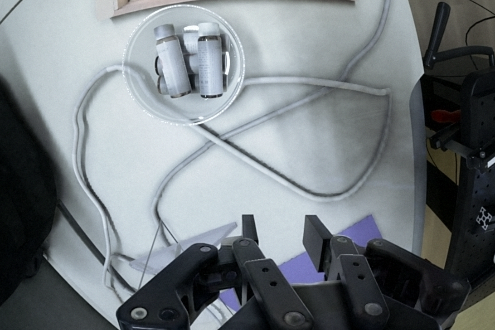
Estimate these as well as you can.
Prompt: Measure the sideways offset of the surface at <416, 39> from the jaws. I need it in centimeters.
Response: right: 20.7

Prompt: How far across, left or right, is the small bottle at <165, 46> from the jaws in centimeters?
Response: left: 9.6

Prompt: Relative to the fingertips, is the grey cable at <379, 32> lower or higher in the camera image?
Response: Higher.

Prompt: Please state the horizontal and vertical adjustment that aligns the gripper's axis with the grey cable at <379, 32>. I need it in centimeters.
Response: right: 14.4; up: 18.1

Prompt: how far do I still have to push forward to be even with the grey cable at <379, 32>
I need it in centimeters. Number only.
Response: 12.5

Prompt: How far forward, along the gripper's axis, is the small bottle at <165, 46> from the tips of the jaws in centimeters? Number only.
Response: 10.2

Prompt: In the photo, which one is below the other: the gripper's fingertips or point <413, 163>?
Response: The gripper's fingertips.

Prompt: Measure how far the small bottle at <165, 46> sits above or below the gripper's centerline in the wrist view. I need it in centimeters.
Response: up: 14.3

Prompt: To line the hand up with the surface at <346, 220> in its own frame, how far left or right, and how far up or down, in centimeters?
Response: right: 14.9; down: 8.7

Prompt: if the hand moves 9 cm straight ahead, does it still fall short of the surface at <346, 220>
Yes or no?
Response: Yes.

